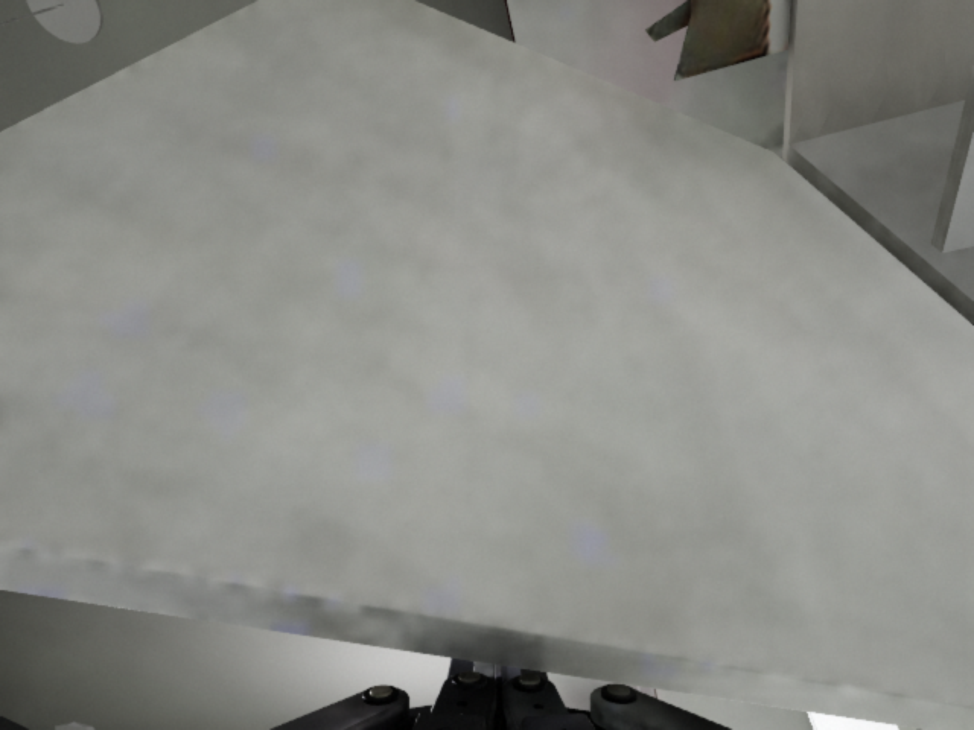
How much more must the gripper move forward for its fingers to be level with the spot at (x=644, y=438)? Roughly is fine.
~2 cm.

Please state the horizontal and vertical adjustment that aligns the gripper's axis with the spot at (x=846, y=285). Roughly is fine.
26 cm right; 18 cm up.

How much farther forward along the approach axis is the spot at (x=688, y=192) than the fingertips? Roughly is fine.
~27 cm.

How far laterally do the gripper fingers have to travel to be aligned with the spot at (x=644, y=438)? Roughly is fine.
5 cm right.

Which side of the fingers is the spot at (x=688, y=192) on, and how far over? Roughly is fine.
16 cm right.

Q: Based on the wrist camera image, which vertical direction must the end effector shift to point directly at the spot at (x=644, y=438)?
Up.

